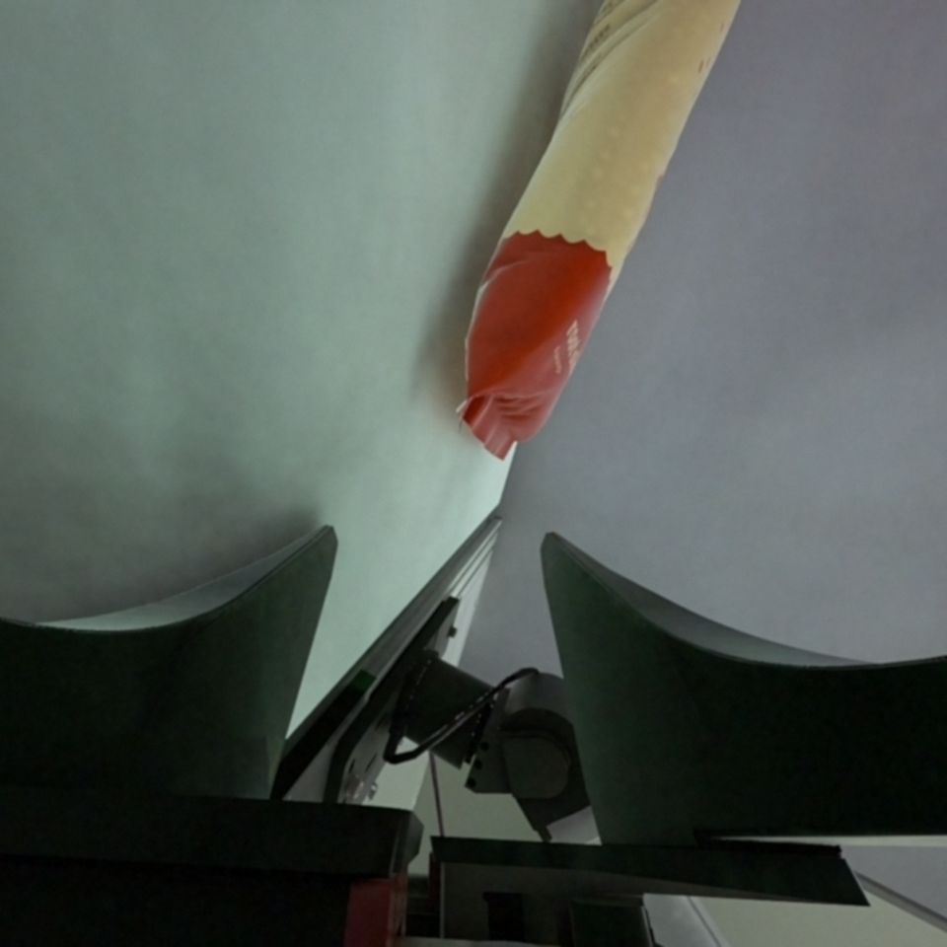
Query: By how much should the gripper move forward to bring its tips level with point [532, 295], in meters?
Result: 0.094 m
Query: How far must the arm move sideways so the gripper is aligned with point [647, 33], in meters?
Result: right by 0.085 m
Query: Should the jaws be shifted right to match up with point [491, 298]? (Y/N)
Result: Y
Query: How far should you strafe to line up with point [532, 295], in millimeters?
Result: right by 37 mm
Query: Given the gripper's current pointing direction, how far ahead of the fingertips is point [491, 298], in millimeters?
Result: 99 mm
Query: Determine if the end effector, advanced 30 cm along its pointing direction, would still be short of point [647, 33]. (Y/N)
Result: N
